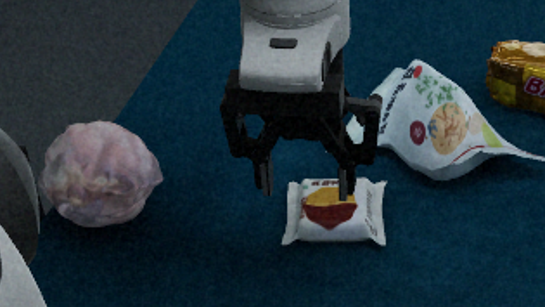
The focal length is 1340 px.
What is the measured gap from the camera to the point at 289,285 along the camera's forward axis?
4.111 feet

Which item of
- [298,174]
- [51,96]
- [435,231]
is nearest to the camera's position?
[435,231]

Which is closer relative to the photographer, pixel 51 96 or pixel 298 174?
pixel 298 174

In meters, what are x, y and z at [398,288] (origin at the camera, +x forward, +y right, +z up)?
(1.231, 0.113, -0.121)

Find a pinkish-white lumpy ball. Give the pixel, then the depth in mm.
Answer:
[111, 167], 1293 mm

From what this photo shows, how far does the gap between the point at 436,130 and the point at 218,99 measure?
0.933 feet

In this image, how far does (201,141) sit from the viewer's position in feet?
4.740

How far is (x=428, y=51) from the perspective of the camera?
1.518 meters

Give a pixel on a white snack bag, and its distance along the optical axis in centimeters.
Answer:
(447, 146), 131.3 centimeters

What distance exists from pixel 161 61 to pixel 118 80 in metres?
1.298

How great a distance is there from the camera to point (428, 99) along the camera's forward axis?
53.09 inches

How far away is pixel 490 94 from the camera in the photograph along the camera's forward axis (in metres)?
1.424

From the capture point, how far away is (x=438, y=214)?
4.272ft

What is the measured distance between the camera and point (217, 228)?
133.0cm

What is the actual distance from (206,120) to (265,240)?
0.215 meters

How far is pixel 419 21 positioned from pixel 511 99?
0.676 feet

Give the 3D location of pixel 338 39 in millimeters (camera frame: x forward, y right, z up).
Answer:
(1062, 52, 90)

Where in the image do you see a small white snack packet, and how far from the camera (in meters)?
(364, 217), 1.279 meters

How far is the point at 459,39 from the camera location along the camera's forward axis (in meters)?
1.528
